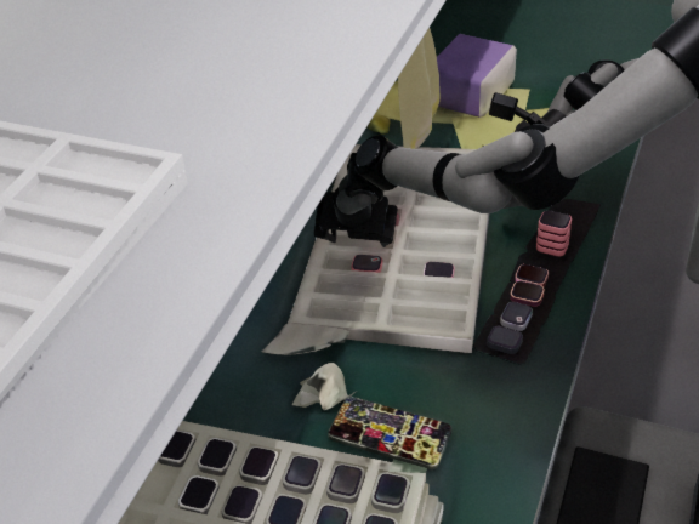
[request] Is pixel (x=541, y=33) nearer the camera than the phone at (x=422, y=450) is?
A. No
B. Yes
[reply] A
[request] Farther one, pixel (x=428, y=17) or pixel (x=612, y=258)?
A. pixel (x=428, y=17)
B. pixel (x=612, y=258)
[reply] B
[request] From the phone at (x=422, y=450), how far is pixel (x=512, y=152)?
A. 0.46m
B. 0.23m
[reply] A
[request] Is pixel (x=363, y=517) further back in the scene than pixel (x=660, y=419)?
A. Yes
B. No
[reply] B
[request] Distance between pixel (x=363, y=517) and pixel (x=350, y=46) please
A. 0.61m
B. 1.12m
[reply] A
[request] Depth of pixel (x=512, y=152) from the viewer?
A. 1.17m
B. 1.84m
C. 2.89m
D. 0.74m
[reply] A
